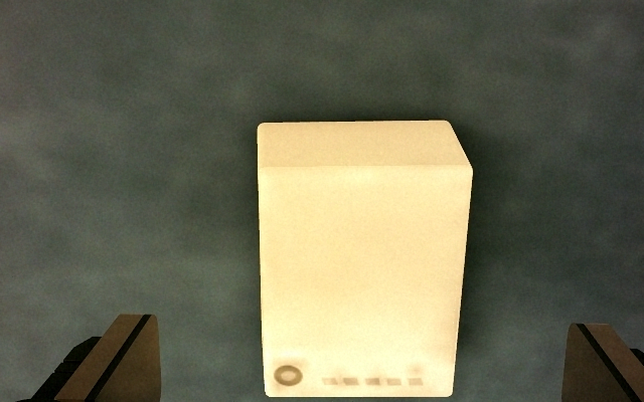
Please report the distance between the lens and the small white box at 399,192. Tell me briefly.
The z-distance from the camera to the small white box at 399,192 is 6.7 inches.

Please report the distance between the lens and the spot at pixel 536,384. Tell me briefly.
The z-distance from the camera to the spot at pixel 536,384 is 9.0 inches.

Please report the distance between the lens and the spot at pixel 65,361. Tell me briefly.
The z-distance from the camera to the spot at pixel 65,361 is 5.3 inches.

Please report the distance between the lens and the spot at pixel 253,13. Tell me briefly.
The z-distance from the camera to the spot at pixel 253,13 is 6.9 inches.

Please report the distance between the lens and the spot at pixel 626,255. Tell me briefly.
The z-distance from the camera to the spot at pixel 626,255 is 8.1 inches.

Please report the distance between the lens and the spot at pixel 175,187. Tell me briefly.
The z-distance from the camera to the spot at pixel 175,187 is 7.8 inches.

Please tell me the depth of the spot at pixel 90,317 as seen from the camera. Tell me briefly.
The distance between the lens and the spot at pixel 90,317 is 8.7 inches.

